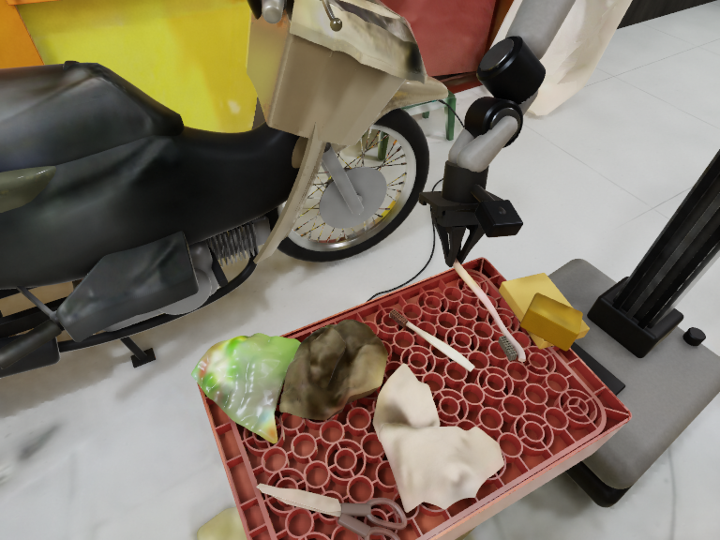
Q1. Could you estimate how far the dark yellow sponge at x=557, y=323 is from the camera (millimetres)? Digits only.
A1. 588

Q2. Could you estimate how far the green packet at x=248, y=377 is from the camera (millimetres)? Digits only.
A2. 559

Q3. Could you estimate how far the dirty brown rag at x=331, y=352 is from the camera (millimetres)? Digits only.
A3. 554

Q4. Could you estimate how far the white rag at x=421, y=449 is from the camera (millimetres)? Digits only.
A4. 515

